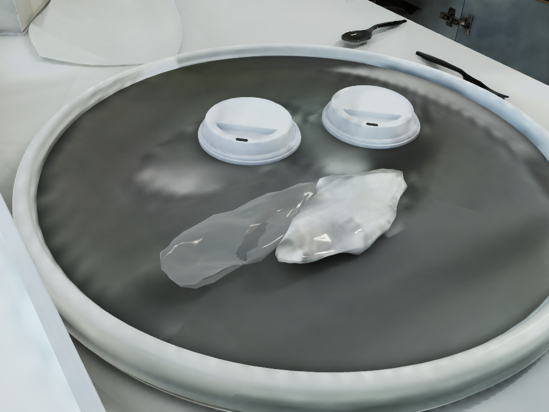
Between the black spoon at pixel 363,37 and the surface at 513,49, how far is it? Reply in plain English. Roughly 1019 mm in a straight line.
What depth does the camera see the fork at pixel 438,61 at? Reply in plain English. Maybe 686 mm.
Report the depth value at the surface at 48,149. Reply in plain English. It's about 485 mm away.
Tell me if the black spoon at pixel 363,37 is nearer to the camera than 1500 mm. yes
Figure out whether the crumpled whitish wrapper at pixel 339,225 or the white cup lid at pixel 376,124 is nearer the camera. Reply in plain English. It's the crumpled whitish wrapper.
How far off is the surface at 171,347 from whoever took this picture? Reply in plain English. About 319 mm.
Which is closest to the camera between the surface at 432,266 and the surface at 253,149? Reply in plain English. It looks like the surface at 432,266 is nearer.
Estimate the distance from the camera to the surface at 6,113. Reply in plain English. Looks like 575 mm.
